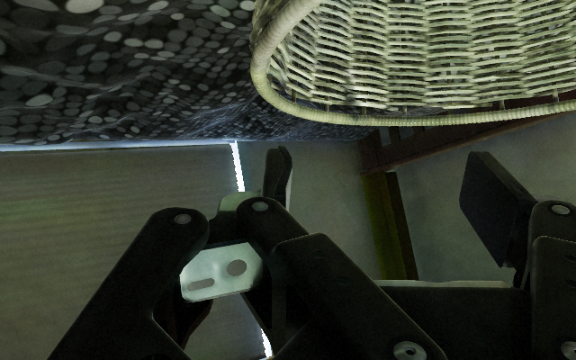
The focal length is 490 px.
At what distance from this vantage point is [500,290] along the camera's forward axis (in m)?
0.098

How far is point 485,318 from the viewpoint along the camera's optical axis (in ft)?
0.297

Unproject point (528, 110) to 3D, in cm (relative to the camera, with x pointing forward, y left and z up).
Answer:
(35.4, -17.4, 5.0)

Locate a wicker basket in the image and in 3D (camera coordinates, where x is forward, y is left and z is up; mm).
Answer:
(262, 47), at (199, 10, 54)

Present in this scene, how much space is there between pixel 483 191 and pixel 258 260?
0.076 m

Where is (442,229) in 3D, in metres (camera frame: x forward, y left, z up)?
(1.607, -0.505, -0.163)

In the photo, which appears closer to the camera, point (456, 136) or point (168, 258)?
point (168, 258)

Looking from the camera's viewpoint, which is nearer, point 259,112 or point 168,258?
point 168,258

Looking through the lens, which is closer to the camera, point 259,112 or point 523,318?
point 523,318

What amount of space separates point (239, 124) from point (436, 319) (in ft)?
3.878

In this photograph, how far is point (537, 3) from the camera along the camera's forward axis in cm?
34.8

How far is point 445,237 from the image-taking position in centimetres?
160.0

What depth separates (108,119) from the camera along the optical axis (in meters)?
1.047

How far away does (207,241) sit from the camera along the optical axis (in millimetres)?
116

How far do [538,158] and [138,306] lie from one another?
1.419 meters

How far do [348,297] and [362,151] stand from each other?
160.5cm

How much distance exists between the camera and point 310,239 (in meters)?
0.100

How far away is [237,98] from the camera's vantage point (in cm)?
98.2
